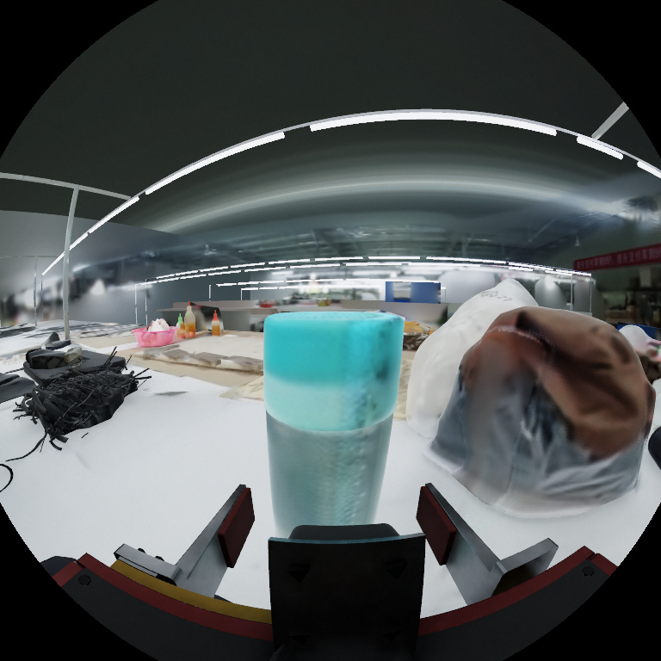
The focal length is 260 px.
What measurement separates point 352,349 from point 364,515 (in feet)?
0.32

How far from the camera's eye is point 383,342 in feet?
0.35

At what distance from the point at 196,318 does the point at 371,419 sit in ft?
5.50

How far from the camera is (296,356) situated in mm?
104

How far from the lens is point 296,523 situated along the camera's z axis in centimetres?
11.4

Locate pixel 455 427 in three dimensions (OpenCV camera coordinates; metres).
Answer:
(0.151, 0.116, 0.269)

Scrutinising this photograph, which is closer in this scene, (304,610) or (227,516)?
(304,610)

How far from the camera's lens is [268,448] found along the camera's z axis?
0.13 meters

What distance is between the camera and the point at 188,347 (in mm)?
1067

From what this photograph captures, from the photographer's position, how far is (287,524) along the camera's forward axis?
11.8 centimetres

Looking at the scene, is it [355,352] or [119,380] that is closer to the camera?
[355,352]

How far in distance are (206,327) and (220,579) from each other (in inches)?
67.21

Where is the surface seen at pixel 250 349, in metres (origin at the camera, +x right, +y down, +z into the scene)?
(-0.336, 0.082, 1.045)

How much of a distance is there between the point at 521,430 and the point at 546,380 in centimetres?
5.1

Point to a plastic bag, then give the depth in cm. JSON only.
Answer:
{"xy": [542, 446], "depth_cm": 15.5}

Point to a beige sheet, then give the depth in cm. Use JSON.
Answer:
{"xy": [256, 388], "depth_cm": 59.6}

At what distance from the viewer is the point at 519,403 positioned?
0.19 metres

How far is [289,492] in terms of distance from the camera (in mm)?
114

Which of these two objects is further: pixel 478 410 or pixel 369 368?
pixel 478 410

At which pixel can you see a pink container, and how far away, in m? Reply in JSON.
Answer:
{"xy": [166, 338], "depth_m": 1.130}
